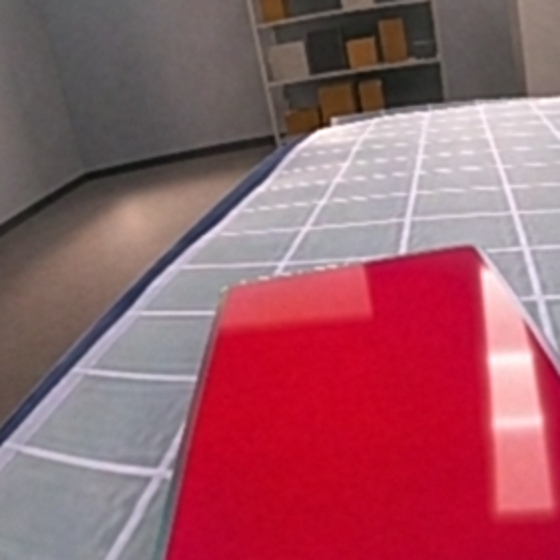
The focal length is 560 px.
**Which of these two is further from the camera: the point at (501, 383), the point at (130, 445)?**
Of the point at (501, 383) and the point at (130, 445), the one with the larger depth is the point at (130, 445).

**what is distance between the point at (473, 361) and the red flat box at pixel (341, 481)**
The distance from the point at (473, 361) to the red flat box at pixel (341, 481) is 39 mm.

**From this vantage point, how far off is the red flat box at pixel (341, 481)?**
In camera coordinates, the red flat box at pixel (341, 481) has a depth of 87 mm.

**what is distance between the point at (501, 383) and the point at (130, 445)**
A straight line from the point at (501, 383) to the point at (130, 445) would be 95 mm long.

